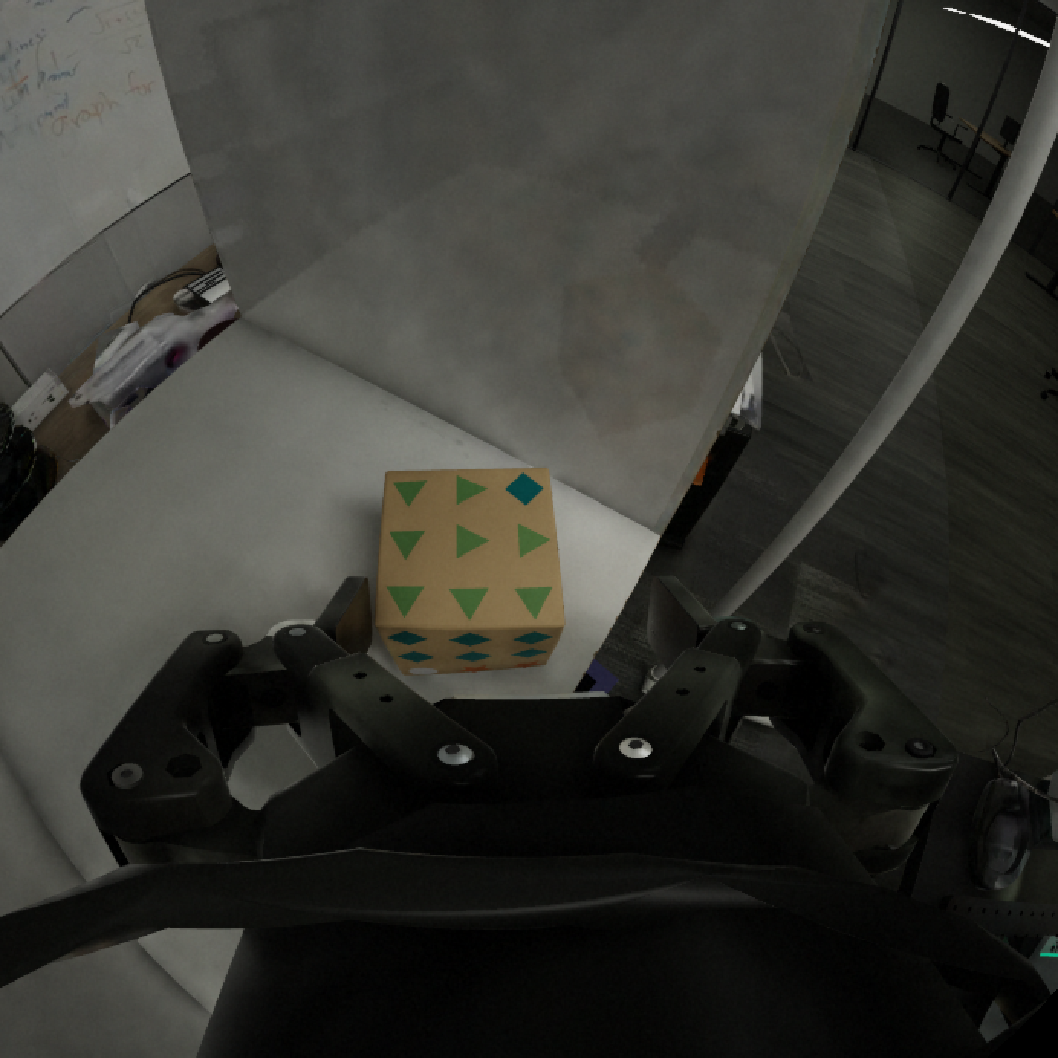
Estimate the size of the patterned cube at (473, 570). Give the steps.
Physical span ~ 5.7 cm
Endpoints: (376, 574), (559, 567)
Span in pixels = sqrt((559 - 376)**2 + (574 - 567)**2) = 183 px
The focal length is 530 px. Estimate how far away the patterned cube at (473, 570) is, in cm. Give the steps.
Distance = focal length * physical span / span in pixels = 530 * 5.7 / 183 = 16.5 cm
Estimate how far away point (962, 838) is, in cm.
26.9
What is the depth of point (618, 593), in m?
0.22
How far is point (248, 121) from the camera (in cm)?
18.4
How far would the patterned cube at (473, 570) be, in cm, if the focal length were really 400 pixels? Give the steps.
Distance = focal length * physical span / span in pixels = 400 * 5.7 / 183 = 12.5 cm
